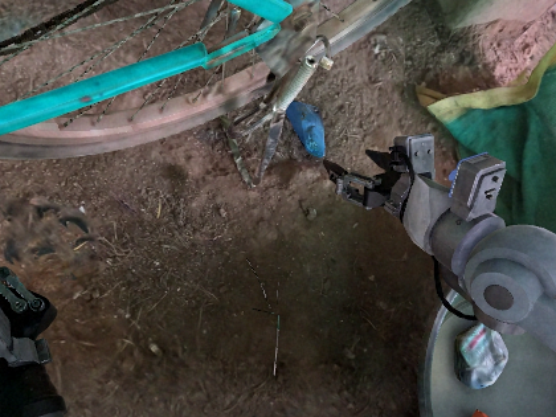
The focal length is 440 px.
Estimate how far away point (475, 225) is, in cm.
44.7
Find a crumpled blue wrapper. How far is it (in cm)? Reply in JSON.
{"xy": [311, 122], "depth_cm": 70.6}
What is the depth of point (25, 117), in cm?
30.5
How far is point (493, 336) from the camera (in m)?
0.686
